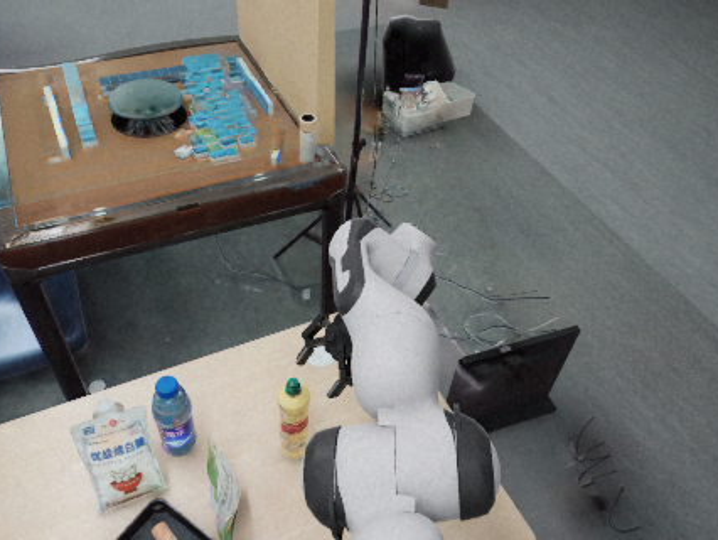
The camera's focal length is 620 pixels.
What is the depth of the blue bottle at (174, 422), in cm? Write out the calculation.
Physical size ≈ 6.9 cm
Edges: (156, 427), (193, 417)
Apparent size = √((193 - 156)² + (427 - 417)²) = 38 px
Depth = focal length · physical size / apparent size = 620 · 6.9 / 38 = 112.6 cm
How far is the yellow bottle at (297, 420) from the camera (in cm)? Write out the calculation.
Physical size ≈ 6.0 cm
Edges: (278, 420), (310, 420)
Apparent size = 310 - 278 = 32 px
Depth = focal length · physical size / apparent size = 620 · 6.0 / 32 = 116.2 cm
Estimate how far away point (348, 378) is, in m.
1.110
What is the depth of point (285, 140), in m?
1.970
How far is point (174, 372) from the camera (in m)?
1.377
